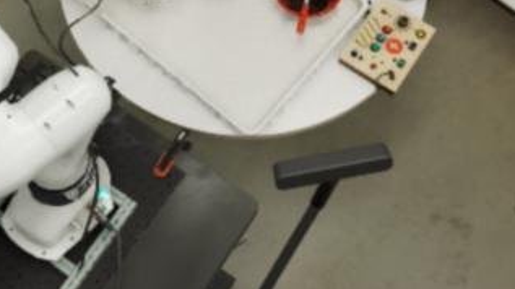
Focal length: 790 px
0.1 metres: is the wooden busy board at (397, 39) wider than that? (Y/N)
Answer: Y.
